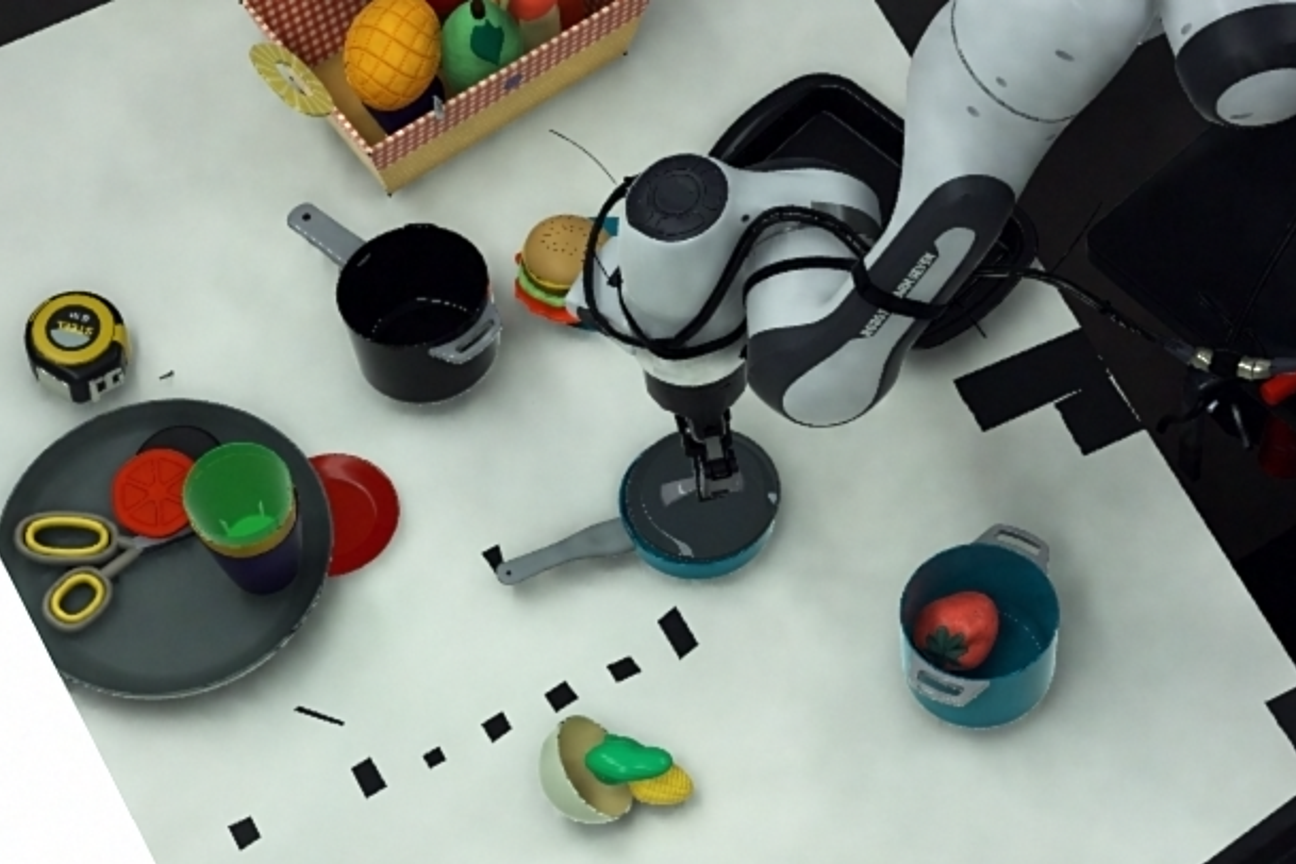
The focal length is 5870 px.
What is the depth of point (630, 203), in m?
3.93
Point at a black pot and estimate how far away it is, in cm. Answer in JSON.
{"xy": [426, 316], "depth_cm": 437.8}
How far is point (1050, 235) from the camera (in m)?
5.29
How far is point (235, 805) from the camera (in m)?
4.18
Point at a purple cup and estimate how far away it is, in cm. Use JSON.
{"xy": [275, 560], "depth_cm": 419.6}
